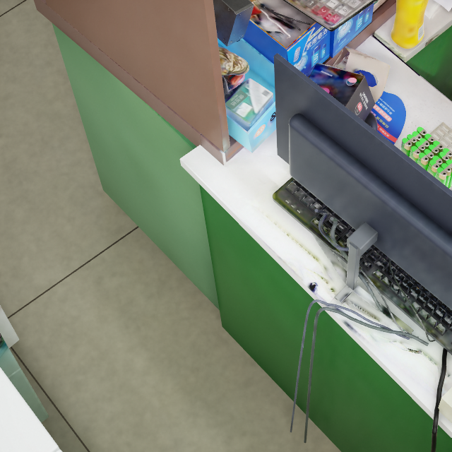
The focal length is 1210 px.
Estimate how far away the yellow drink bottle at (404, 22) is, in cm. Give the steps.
Real size ≈ 5.8 cm
Opposite edges: (394, 21), (423, 25)
Size in the image = √((423 − 394)² + (25 − 21)²) = 29 px
Depth = focal length × real size ÷ size in the image = 1210 × 5.8 ÷ 29 = 242.0 cm
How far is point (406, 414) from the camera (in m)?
2.227
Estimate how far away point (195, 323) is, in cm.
299.2
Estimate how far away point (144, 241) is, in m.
3.105
